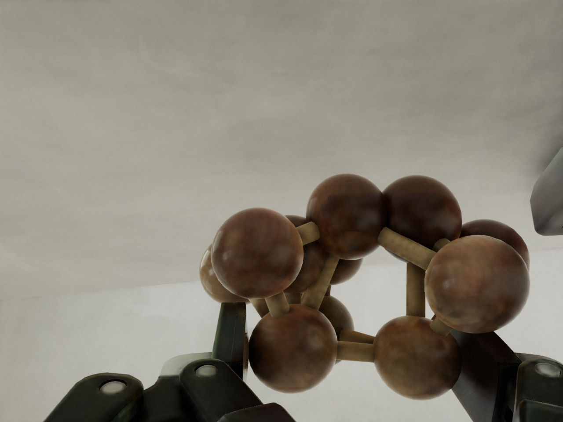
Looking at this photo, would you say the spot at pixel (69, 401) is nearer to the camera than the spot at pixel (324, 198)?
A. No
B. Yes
B
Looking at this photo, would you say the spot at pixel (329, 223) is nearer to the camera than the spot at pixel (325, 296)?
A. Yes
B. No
A
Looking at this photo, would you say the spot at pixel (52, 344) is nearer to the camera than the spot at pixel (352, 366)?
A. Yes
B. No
B
